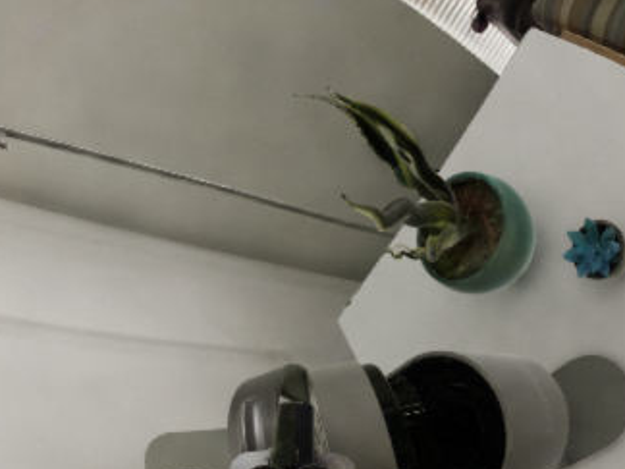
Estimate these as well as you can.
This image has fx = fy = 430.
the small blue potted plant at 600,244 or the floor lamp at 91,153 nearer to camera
the small blue potted plant
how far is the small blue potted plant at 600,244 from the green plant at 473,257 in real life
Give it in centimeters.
14 cm
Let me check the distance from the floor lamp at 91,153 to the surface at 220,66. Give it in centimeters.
38 cm
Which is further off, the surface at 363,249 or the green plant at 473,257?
the surface at 363,249
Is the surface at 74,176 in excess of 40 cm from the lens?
yes
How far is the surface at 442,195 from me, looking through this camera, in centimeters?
45 cm
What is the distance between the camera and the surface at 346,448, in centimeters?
17 cm
